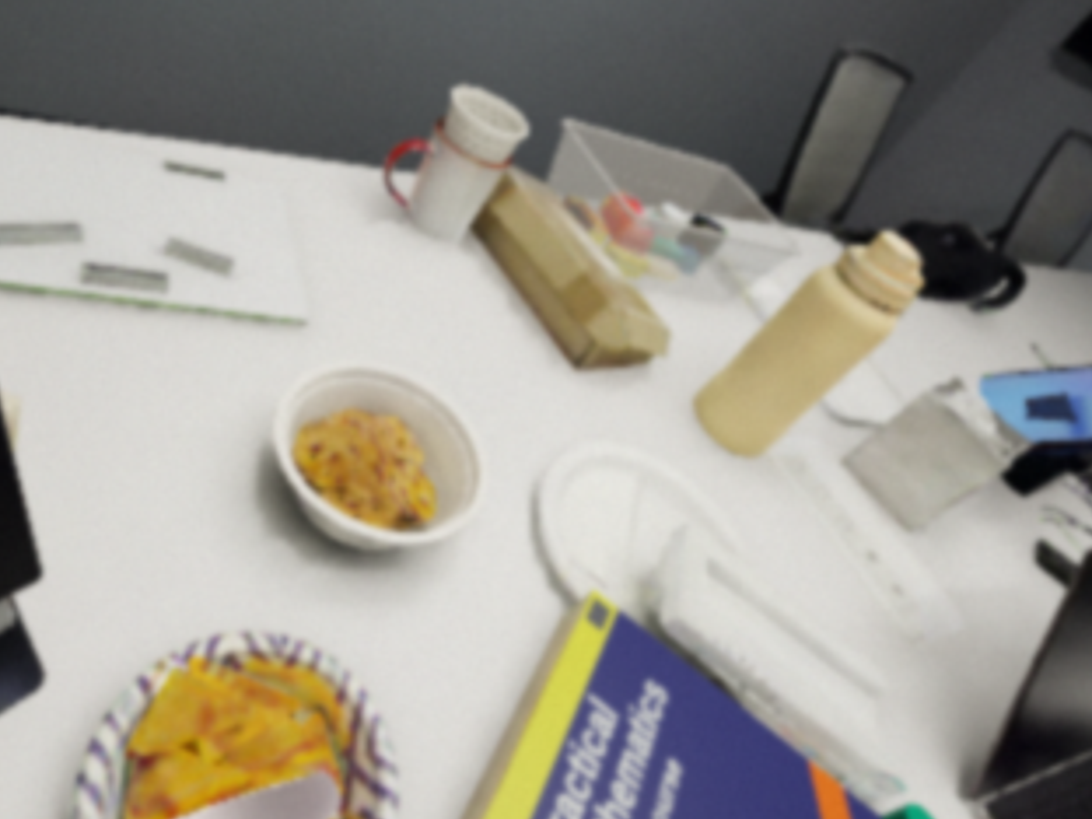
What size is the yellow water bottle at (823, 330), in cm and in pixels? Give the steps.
Real span ≈ 26.2 cm
Opposite edges: (714, 440), (909, 245)
Span in the image = √((909 − 714)² + (440 − 245)²) = 276 px
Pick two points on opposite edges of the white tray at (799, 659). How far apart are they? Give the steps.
Real span ≈ 21.7 cm
Opposite edges: (654, 564), (878, 740)
Span in the image = √((878 − 654)² + (740 − 564)²) = 285 px
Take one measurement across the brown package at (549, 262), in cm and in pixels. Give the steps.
Real span ≈ 24.4 cm
Opposite edges: (491, 192), (633, 363)
Span in the image = √((633 − 491)² + (363 − 192)²) = 222 px
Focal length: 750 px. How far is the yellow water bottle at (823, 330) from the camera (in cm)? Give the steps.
Depth = focal length × real span / span in the image = 750 × 26.2 / 276 = 71.2 cm
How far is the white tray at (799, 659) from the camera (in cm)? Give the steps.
Depth = focal length × real span / span in the image = 750 × 21.7 / 285 = 57.1 cm
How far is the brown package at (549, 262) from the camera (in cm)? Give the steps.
Depth = focal length × real span / span in the image = 750 × 24.4 / 222 = 82.4 cm
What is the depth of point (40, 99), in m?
1.742
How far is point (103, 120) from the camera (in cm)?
183.8
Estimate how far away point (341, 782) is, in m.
0.390
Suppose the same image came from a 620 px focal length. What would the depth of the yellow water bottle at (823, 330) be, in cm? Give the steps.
Depth = focal length × real span / span in the image = 620 × 26.2 / 276 = 58.9 cm
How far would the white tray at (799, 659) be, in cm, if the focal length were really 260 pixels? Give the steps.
Depth = focal length × real span / span in the image = 260 × 21.7 / 285 = 19.8 cm
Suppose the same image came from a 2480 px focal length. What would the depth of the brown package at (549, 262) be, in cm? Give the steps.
Depth = focal length × real span / span in the image = 2480 × 24.4 / 222 = 272.6 cm
